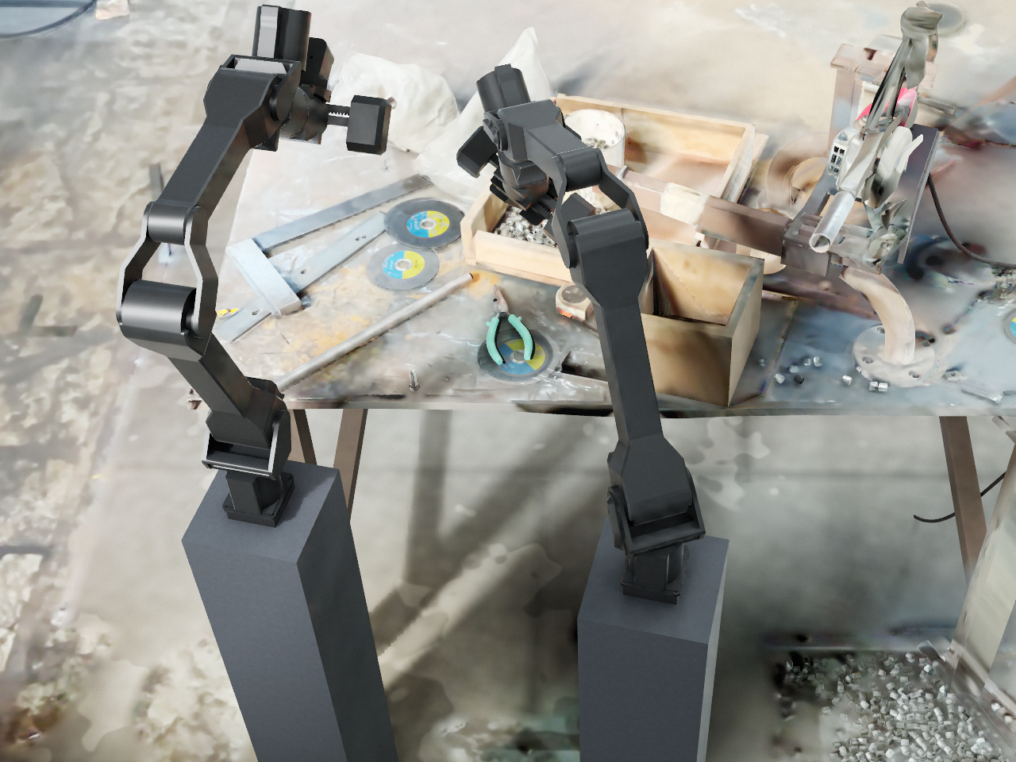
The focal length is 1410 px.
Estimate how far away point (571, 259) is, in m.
1.377
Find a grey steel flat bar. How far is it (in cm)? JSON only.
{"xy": [354, 242], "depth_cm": 193.3}
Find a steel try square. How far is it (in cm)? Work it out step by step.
Location: (350, 210)
Opposite edges: (258, 243), (424, 178)
Span in the image = √((424 − 258)² + (243 − 178)²) = 178 px
Physical span ≈ 26.0 cm
Depth = focal length × physical span / span in the image = 1410 × 26.0 / 178 = 206.0 cm
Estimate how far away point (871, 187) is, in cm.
150.3
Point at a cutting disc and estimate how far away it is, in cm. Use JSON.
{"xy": [409, 278], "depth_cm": 187.9}
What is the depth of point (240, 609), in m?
1.669
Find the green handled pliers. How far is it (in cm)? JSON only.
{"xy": [490, 342], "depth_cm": 176.6}
